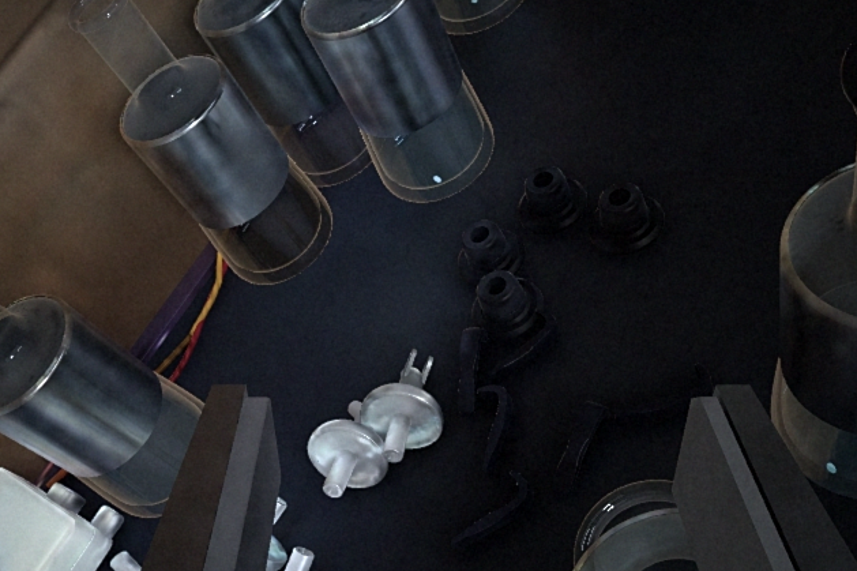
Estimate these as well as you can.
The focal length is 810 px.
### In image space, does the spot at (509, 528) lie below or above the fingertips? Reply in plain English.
The spot at (509, 528) appears below the fingertips in the photo.

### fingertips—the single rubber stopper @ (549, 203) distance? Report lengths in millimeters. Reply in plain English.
Straight-line range from the fingertips to the single rubber stopper @ (549, 203): 290 millimeters.

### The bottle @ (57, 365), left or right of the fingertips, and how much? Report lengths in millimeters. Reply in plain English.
Seen from the wrist camera, the bottle @ (57, 365) is offset from the fingertips by 140 millimeters left.

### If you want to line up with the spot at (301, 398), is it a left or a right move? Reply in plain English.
Aligning the TCP with the spot at (301, 398) requires a shift to the left.

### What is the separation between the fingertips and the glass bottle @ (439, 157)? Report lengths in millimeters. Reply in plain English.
Measured at the fingertips, my distance to the glass bottle @ (439, 157) is 314 millimeters.

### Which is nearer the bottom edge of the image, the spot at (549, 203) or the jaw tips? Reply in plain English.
The jaw tips are nearer the bottom of the image than the spot at (549, 203).

